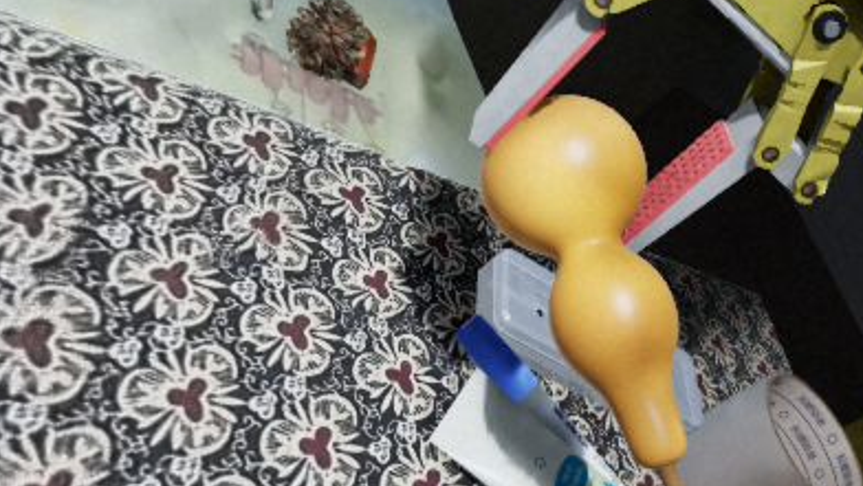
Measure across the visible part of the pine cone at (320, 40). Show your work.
Physical span ≈ 5.7 cm
Edge pixels: (293, 54), (363, 19)
Span in the image = √((363 − 293)² + (54 − 19)²) = 78 px
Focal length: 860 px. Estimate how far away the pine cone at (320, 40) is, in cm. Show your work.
Depth = focal length × physical span ÷ span in the image = 860 × 5.7 ÷ 78 = 62.8 cm
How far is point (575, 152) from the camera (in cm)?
27.4
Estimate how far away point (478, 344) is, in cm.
38.2
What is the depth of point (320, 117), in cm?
61.8
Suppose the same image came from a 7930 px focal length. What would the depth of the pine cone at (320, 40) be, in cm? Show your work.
Depth = focal length × physical span ÷ span in the image = 7930 × 5.7 ÷ 78 = 579.5 cm
